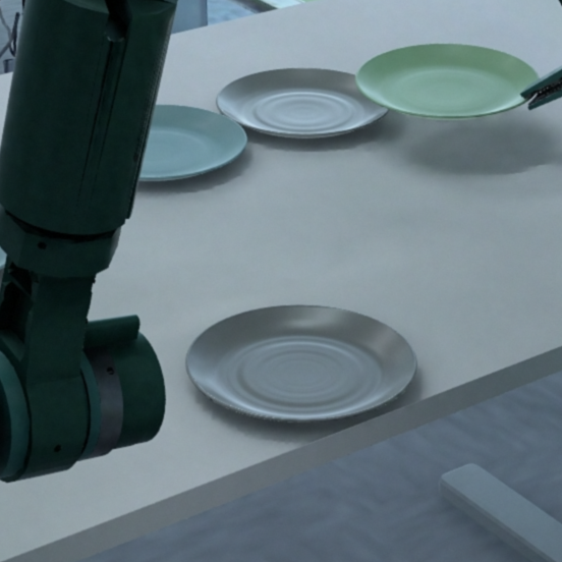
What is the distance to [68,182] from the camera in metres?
0.854

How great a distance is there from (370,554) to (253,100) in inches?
32.30

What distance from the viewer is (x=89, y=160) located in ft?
2.786

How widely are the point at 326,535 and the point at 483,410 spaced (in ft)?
1.357

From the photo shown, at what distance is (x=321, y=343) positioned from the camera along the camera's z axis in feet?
5.067

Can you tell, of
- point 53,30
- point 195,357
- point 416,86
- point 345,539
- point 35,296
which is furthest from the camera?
point 345,539

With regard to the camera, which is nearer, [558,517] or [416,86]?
[416,86]

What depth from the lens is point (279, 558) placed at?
8.437 ft

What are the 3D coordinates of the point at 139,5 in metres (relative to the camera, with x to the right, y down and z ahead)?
(-0.061, -0.120, 0.825)

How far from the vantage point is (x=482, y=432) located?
9.382ft

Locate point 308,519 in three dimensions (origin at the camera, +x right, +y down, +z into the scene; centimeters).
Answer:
(3.9, 33.5, 265.3)

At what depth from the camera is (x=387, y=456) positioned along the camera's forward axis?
9.180ft

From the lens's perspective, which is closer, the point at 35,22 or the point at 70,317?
the point at 35,22

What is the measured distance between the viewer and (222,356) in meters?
1.522

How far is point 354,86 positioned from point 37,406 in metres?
1.154

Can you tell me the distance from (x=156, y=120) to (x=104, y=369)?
1.019 meters

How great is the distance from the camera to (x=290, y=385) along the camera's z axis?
1.485 meters
